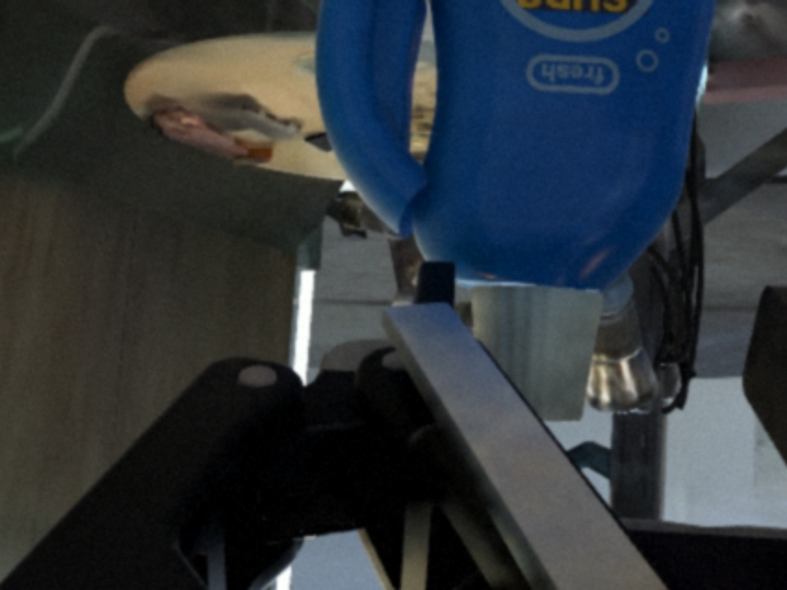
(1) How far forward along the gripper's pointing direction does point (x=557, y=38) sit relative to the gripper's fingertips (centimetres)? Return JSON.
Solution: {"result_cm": 1.0}
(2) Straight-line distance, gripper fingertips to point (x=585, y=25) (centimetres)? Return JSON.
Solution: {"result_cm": 5.2}
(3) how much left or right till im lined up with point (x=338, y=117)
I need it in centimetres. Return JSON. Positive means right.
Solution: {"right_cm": -4.8}
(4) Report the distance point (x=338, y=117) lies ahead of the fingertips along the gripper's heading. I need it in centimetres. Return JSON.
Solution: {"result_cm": 1.0}
